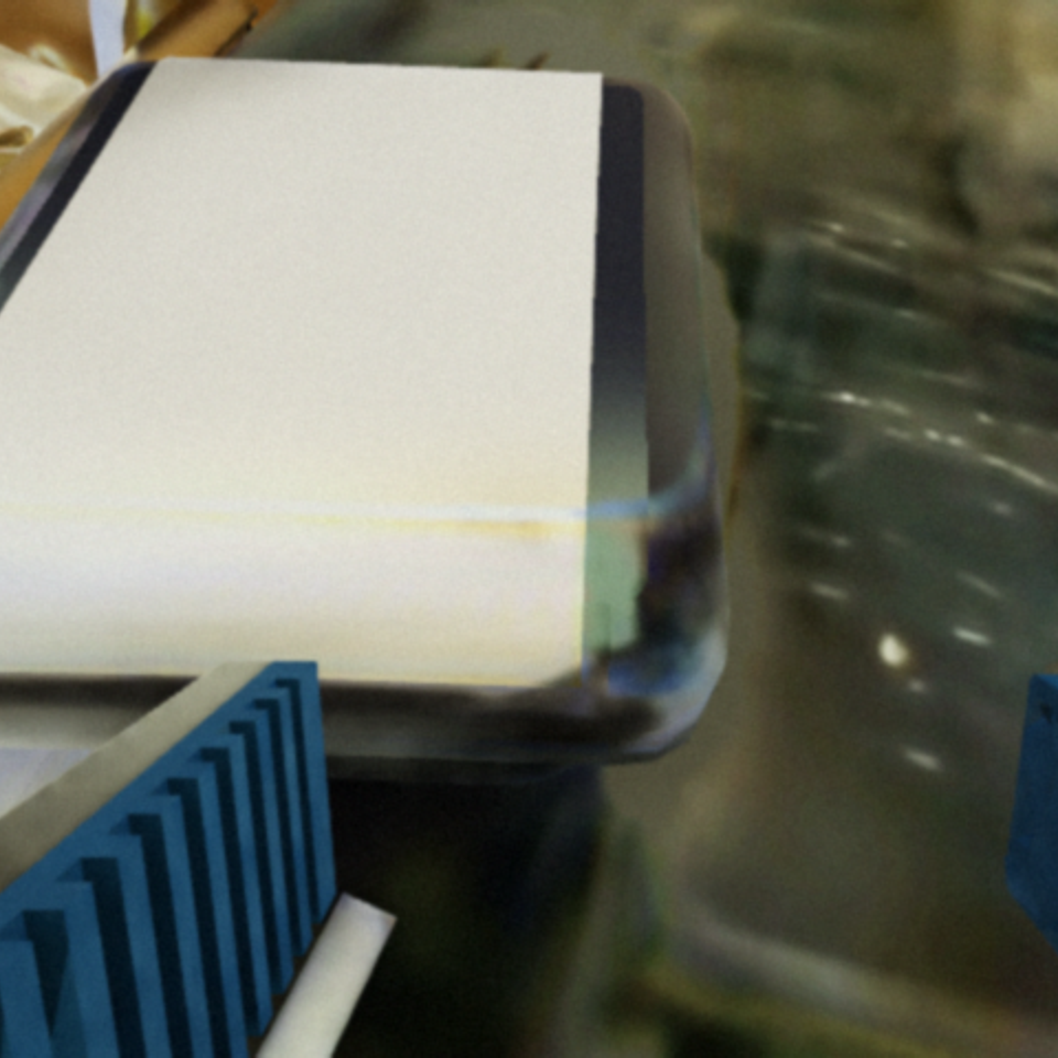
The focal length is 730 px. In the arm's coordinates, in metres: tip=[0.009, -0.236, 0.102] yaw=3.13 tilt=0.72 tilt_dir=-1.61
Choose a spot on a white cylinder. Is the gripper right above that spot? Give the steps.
White cylinder: at (349, 940)
Going straight down, the gripper lands at: (612, 888)
Gap right in the image ≈ -0.062 m
Gap up in the image ≈ -0.012 m
Image right, in the arm's axes = (cos(yaw), sin(yaw)) = (cos(3.13), sin(3.13)) = (-1.000, 0.012)
Image up, in the arm's axes = (-sin(yaw), cos(yaw)) = (-0.012, -1.000)
Move = gap right * image right + gap up * image up = -0.062 * (-1.000, 0.012) + (-0.012) * (-0.012, -1.000) = (0.062, 0.011) m
Goal = tip + move = (0.009, -0.236) + (0.062, 0.011) = (0.071, -0.225) m
Distance to move = sqrt(0.062^2 + 0.011^2) = 0.063 m
Lined up (within 0.02 m)? 0.063 >= 0.02, so no
